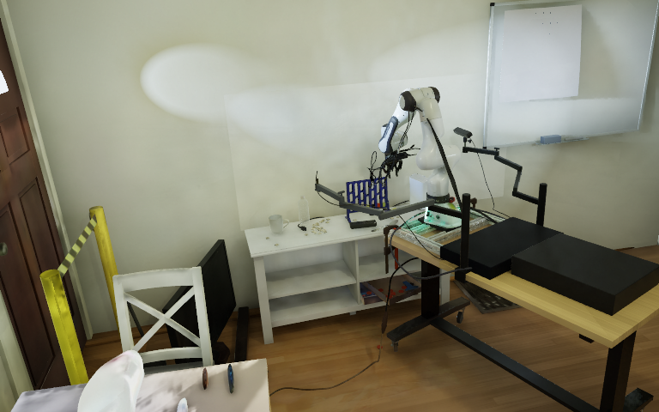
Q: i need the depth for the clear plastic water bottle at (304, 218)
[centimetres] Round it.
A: approx. 312 centimetres
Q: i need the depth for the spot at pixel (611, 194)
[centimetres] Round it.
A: approx. 376 centimetres
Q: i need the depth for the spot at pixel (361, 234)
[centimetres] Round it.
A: approx. 300 centimetres
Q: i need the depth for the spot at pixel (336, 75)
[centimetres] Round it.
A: approx. 305 centimetres
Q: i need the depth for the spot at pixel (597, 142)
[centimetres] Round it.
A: approx. 359 centimetres
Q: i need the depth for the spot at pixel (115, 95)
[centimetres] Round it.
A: approx. 284 centimetres
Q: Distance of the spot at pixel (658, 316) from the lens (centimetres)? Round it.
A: approx. 314 centimetres
